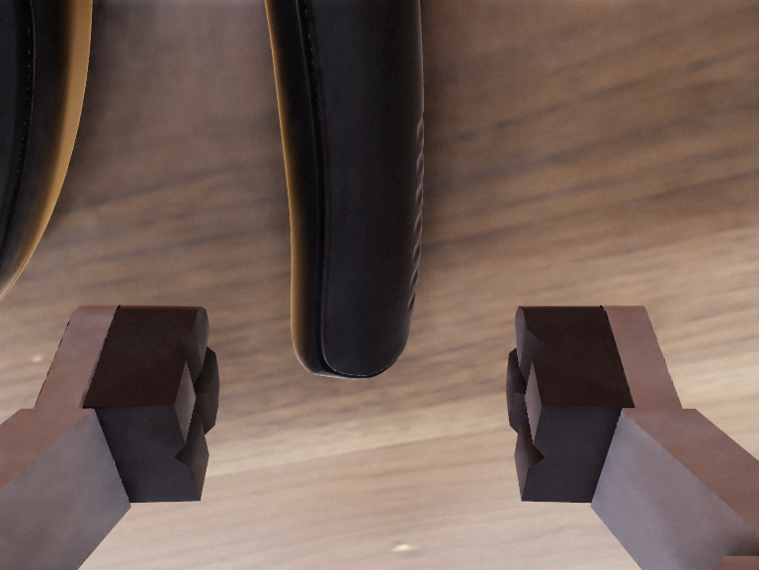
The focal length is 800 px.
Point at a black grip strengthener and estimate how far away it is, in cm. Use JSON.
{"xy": [339, 128], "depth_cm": 9.9}
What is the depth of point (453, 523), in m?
0.205
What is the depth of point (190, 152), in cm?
12.9
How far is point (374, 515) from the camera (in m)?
0.202
